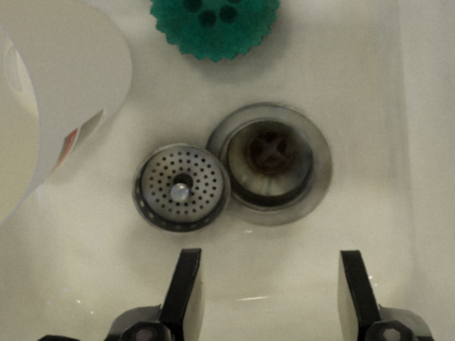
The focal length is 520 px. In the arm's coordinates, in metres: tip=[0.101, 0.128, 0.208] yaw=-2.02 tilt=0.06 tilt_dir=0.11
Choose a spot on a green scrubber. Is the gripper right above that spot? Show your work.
Green scrubber: at (196, 3)
Going straight down, the gripper lands at: (283, 96)
Error right in the image ≈ -0.067 m
Error up in the image ≈ 0.079 m
Image right, in the arm's axes = (cos(yaw), sin(yaw)) = (cos(-2.02), sin(-2.02)) = (-0.434, -0.901)
Image up, in the arm's axes = (-sin(yaw), cos(yaw)) = (0.901, -0.434)
Move = error right × image right + error up × image up = -0.067 × (-0.434, -0.901) + 0.079 × (0.901, -0.434) = (0.100, 0.026) m
Target = tip + move = (0.101, 0.128) + (0.100, 0.026) = (0.201, 0.154) m
Length of the move = √(0.100² + 0.026²) = 0.103 m
Lined up (within 0.02 m)? 0.103 ≥ 0.02, so no
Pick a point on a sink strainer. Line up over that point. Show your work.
Sink strainer: at (174, 187)
Going straight down, the gripper lands at: (283, 96)
Error right in the image ≈ -0.089 m
Error up in the image ≈ -0.069 m
Image right, in the arm's axes = (cos(yaw), sin(yaw)) = (cos(-2.02), sin(-2.02)) = (-0.434, -0.901)
Image up, in the arm's axes = (-sin(yaw), cos(yaw)) = (0.901, -0.434)
Move = error right × image right + error up × image up = -0.089 × (-0.434, -0.901) + (-0.069) × (0.901, -0.434) = (-0.024, 0.110) m
Target = tip + move = (0.101, 0.128) + (-0.024, 0.110) = (0.077, 0.238) m
Length of the move = √((-0.024)² + 0.110²) = 0.113 m
Lined up before the move (within 0.02 m)? 0.113 ≥ 0.02, so no
